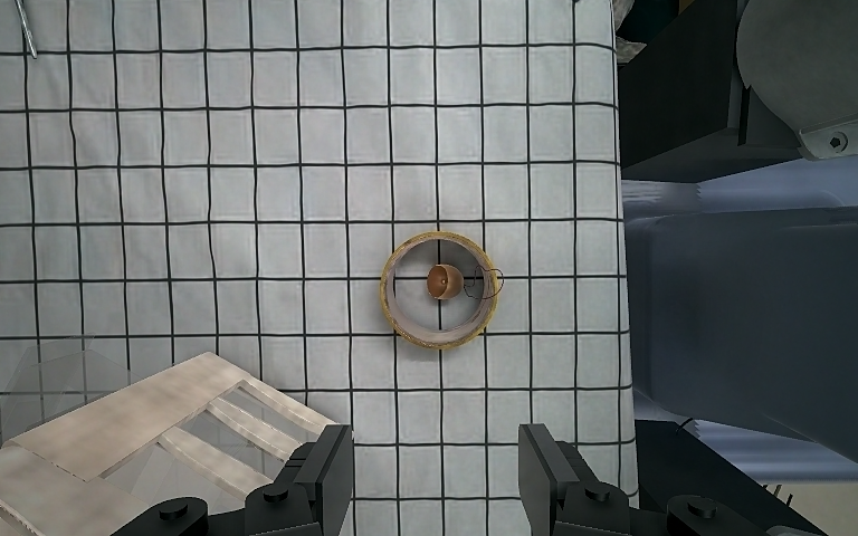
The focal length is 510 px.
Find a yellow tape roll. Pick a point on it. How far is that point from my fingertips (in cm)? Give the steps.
Where the fingertips would meet: at (435, 462), depth ≈ 14.5 cm
Yellow tape roll: at (438, 340), depth ≈ 38.8 cm
Ahead = object depth - fingertip depth = 38.8 - 14.5 = 24.3 cm
Right of the fingertips ≈ 0.5 cm
Down from the fingertips ≈ 0.0 cm
Total distance = sqrt(ahead^2 + right^2 + down^2) = sqrt(24.3^2 + 0.5^2 + 0.0^2) = 24.3 cm
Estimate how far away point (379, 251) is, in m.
0.432
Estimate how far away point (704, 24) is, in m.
0.473
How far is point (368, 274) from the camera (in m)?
0.433
